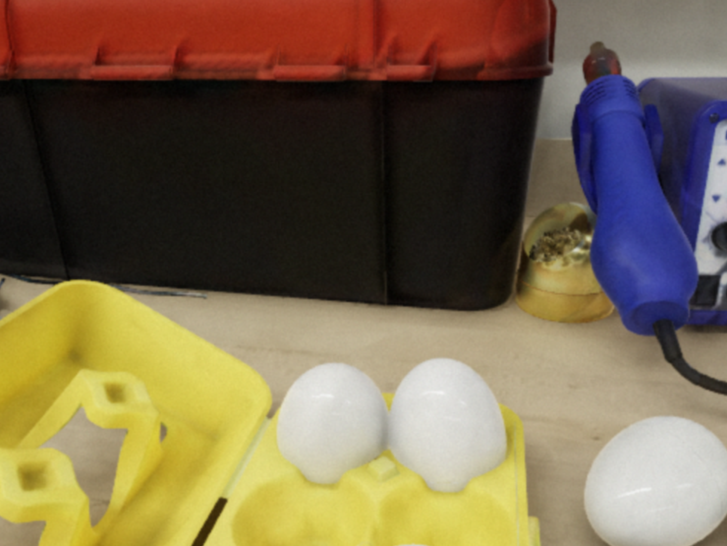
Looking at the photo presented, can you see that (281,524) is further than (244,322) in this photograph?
No

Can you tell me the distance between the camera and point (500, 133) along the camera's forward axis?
38.7 cm

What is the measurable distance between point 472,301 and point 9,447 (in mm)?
277

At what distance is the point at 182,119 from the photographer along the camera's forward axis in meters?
0.434

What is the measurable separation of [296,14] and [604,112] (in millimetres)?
195

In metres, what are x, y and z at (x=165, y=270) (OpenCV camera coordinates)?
(-0.144, -0.002, 0.482)

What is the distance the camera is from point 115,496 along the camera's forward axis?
246 millimetres

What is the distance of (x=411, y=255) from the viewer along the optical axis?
427 millimetres

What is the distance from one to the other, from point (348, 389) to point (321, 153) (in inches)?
8.57

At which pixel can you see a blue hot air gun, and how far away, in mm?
(641, 278), 315 mm

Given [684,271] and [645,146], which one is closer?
[684,271]

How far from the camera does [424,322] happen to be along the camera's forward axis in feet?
1.397

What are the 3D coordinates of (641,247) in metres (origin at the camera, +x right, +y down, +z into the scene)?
(0.139, -0.013, 0.321)

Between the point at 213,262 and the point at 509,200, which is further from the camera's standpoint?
the point at 213,262

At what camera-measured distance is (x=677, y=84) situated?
1.430 feet

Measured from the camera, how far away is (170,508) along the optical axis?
10.14 inches

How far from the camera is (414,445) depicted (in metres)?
0.232

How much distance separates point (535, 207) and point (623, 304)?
1.066ft
